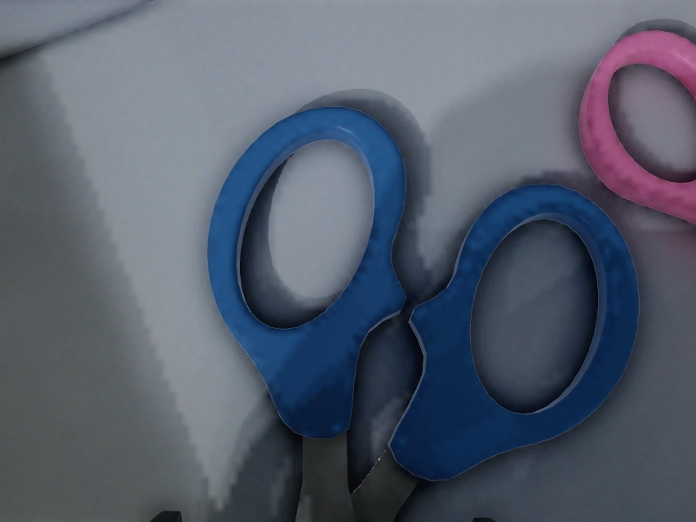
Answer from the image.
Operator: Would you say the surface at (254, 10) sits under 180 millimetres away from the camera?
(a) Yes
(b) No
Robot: a
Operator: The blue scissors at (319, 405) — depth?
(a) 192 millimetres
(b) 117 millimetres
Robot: b
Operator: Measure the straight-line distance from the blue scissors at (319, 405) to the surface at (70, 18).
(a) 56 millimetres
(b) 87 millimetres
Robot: b
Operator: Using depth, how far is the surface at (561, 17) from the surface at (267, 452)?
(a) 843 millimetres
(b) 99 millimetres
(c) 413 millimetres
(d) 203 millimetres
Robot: b
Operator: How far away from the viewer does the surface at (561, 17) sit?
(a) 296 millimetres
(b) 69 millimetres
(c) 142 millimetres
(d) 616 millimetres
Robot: c
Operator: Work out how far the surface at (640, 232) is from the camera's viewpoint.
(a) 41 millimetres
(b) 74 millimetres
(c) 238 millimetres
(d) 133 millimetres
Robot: d
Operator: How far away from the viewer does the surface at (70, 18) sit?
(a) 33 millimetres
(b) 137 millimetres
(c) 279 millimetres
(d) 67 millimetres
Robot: b
